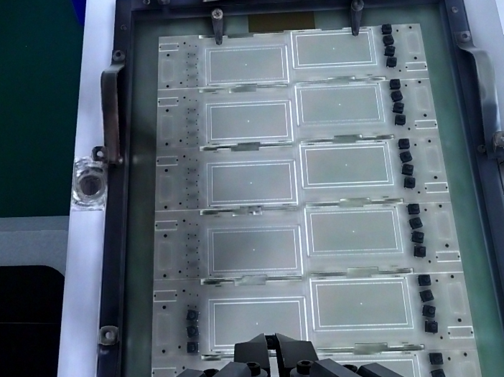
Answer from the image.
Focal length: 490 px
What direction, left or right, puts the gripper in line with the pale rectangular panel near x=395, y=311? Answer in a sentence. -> With respect to the fingers, the pale rectangular panel is located on the right.
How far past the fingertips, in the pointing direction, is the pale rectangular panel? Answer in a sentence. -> Along where the gripper points, the separation between its tips and the pale rectangular panel is 2.6 in.
